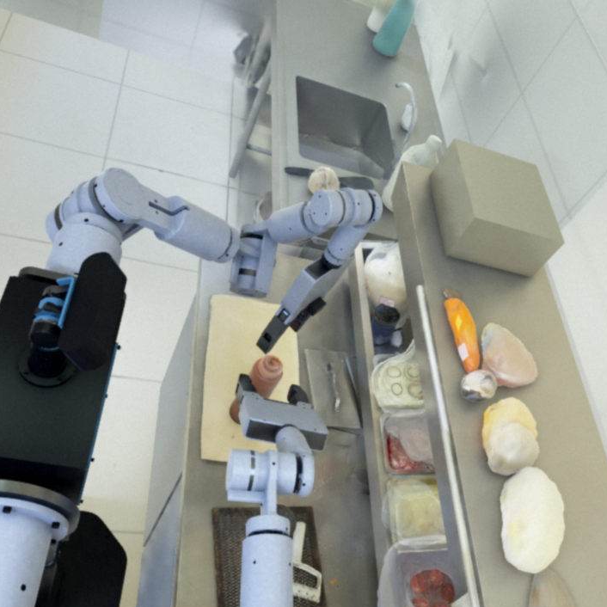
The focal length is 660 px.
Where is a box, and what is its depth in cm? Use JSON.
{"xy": [491, 229], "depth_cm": 150.0}
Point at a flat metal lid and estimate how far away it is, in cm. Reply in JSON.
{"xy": [331, 390], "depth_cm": 178.9}
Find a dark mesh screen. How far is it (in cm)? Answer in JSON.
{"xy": [219, 569], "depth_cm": 139.9}
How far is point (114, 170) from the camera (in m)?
1.187
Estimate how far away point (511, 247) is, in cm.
155.2
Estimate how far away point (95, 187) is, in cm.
116.0
